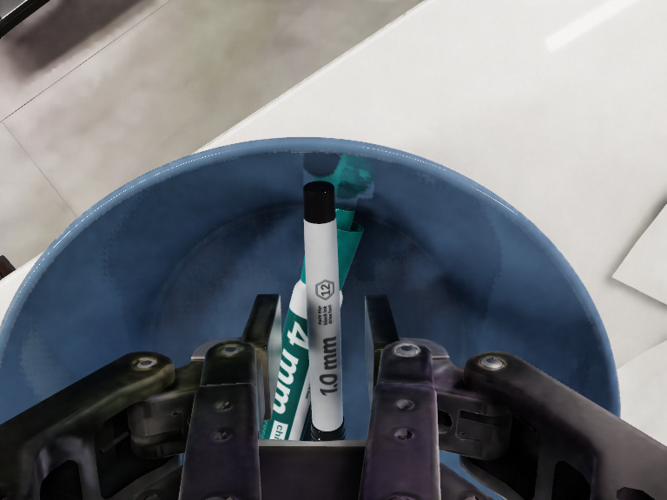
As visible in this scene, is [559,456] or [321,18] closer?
[559,456]

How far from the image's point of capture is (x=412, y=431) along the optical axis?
0.097 meters

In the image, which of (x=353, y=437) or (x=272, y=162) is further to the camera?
(x=353, y=437)

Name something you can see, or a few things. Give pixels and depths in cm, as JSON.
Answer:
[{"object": "felt pen", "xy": [327, 305], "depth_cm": 17.6}]

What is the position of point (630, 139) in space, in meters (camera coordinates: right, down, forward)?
(0.104, -0.039, 0.203)

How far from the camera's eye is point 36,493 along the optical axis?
95 millimetres

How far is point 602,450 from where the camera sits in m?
0.099

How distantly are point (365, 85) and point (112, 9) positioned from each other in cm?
93.6

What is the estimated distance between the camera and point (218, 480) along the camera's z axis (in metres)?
0.086

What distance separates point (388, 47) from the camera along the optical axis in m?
0.194

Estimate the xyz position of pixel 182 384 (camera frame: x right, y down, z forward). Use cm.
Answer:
(-3.4, 3.0, 13.1)

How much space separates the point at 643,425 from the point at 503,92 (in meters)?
0.147

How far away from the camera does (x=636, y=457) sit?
0.098 metres

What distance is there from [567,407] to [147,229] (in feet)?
0.391

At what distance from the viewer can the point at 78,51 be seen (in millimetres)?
998

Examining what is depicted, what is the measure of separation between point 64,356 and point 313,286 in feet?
0.260

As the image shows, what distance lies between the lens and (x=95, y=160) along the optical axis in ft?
3.454

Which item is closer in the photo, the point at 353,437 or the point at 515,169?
the point at 515,169
